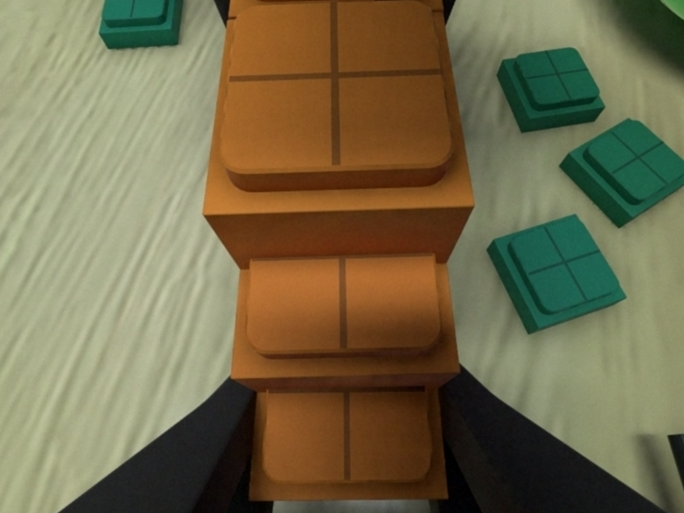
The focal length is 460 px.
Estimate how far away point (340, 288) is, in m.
0.06
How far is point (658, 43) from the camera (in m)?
0.21
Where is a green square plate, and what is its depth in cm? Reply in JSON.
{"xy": [537, 258], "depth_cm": 14.8}
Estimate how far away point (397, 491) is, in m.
0.07
